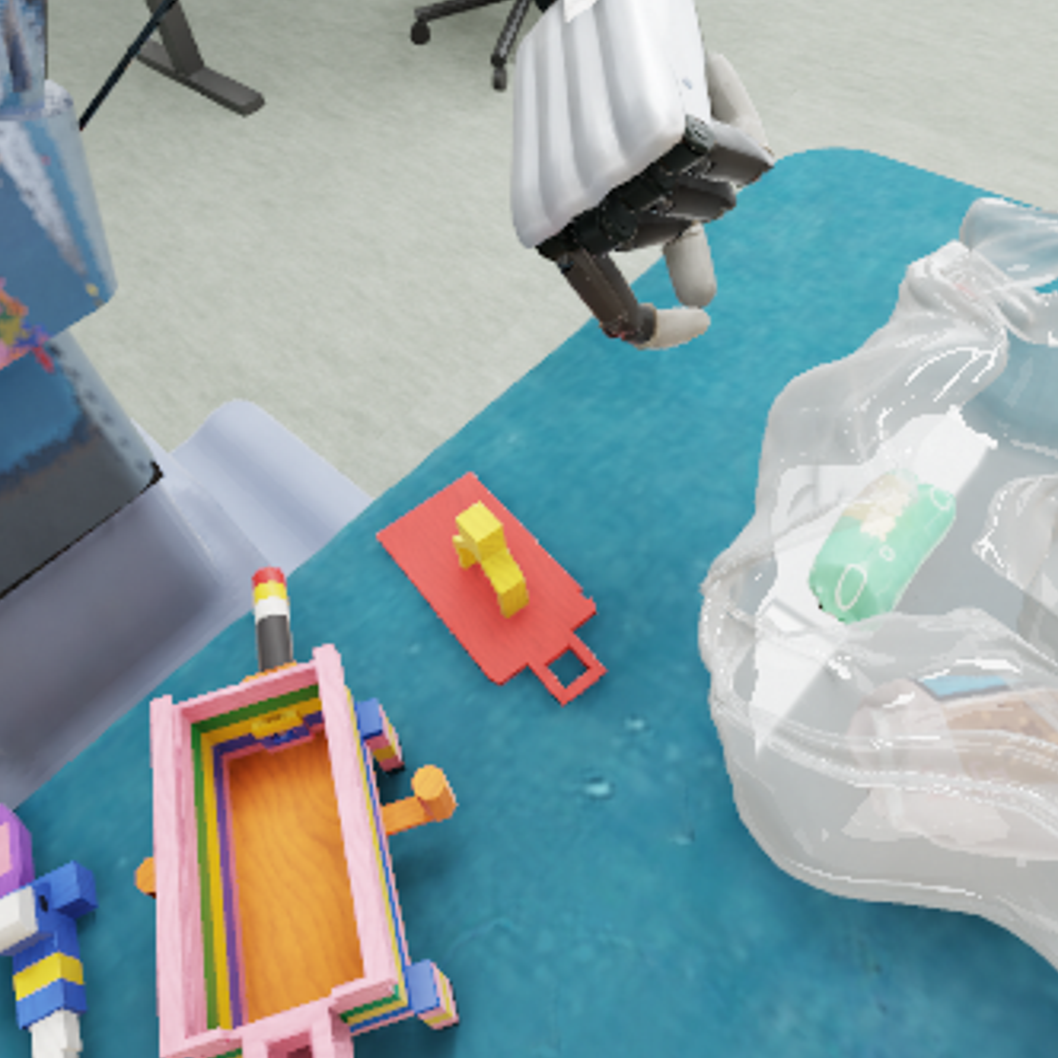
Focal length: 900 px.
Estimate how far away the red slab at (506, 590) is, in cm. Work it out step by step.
Physical size: about 7.2 cm
Endpoints: (453, 633), (551, 555)
Size in pixels = sqrt((551 - 453)^2 + (633 - 555)^2) = 125 px
Distance = focal length * physical size / size in pixels = 900 * 7.2 / 125 = 51.8 cm
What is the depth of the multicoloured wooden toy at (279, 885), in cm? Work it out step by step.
Physical size: about 11.0 cm
Endpoints: (137, 888), (395, 884)
Size in pixels = sqrt((395 - 137)^2 + (888 - 884)^2) = 258 px
Distance = focal length * physical size / size in pixels = 900 * 11.0 / 258 = 38.4 cm
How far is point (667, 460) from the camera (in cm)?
56.3
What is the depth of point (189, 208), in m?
2.13
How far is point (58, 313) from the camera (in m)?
0.45
